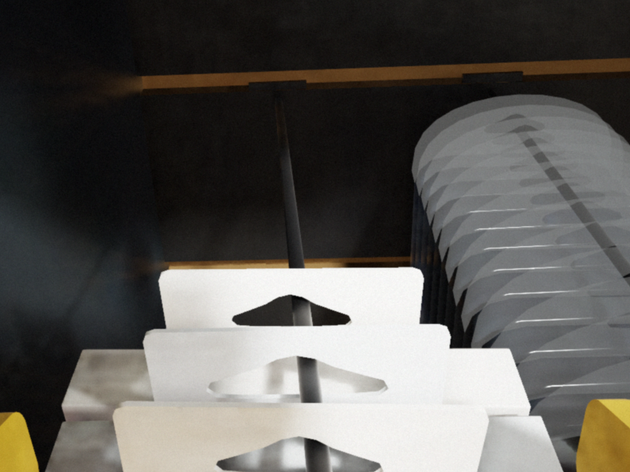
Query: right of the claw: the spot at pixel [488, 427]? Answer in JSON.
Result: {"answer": true}
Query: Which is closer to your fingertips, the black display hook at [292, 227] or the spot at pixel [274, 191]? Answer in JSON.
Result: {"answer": "black display hook at [292, 227]"}
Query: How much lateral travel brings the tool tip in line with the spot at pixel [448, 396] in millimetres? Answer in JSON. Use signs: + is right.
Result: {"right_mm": 28}
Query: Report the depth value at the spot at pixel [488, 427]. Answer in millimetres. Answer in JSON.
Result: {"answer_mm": 116}
